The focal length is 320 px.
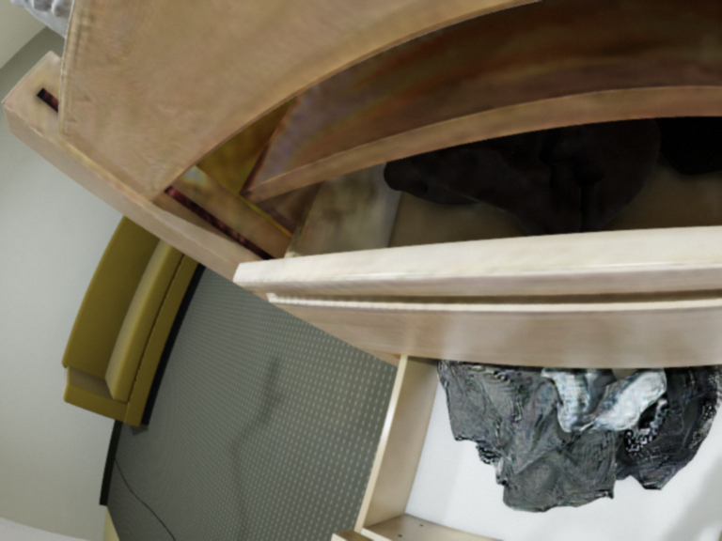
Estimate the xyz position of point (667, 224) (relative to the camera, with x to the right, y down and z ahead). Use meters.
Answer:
(0.309, -0.047, 0.208)

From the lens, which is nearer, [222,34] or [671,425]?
[222,34]

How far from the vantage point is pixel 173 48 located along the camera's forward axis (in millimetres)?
84

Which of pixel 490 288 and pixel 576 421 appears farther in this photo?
pixel 576 421

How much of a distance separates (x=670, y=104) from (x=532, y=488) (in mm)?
399

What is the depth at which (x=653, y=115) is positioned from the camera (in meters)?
0.098

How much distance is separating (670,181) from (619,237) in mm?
275

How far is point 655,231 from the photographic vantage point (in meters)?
0.088

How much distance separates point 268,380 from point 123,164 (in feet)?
4.098

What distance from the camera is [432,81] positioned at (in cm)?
18.7

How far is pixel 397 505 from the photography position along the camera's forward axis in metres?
0.424

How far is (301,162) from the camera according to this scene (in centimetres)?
23.5

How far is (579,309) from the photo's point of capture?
135 mm

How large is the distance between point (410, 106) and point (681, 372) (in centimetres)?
45.3

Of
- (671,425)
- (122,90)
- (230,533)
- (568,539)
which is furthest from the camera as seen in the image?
(230,533)

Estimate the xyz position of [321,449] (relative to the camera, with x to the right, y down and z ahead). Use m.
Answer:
(-0.134, 0.615, 0.959)

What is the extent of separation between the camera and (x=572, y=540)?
10.60 inches

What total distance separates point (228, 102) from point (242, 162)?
252mm

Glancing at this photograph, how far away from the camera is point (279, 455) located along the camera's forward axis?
1.040m

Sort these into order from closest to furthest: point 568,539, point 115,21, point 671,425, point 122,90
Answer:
point 115,21 < point 122,90 < point 671,425 < point 568,539

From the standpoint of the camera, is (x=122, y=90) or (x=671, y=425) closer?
(x=122, y=90)

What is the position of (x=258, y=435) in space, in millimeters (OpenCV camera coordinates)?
(-432, 692, 1153)

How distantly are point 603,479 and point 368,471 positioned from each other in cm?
74.8
